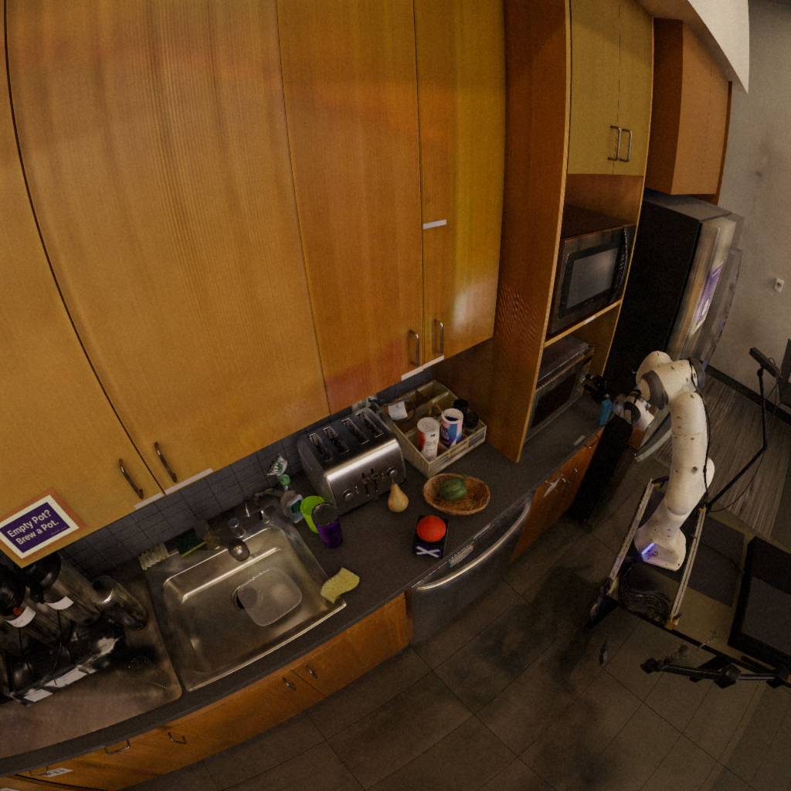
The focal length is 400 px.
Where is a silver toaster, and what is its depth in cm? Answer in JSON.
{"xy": [341, 463], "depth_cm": 122.7}
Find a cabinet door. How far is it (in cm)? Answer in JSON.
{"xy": [256, 705], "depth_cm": 103.5}
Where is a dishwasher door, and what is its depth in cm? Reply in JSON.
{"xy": [476, 559], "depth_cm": 123.1}
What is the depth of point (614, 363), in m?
1.572
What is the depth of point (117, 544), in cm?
107.6
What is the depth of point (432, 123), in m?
0.747
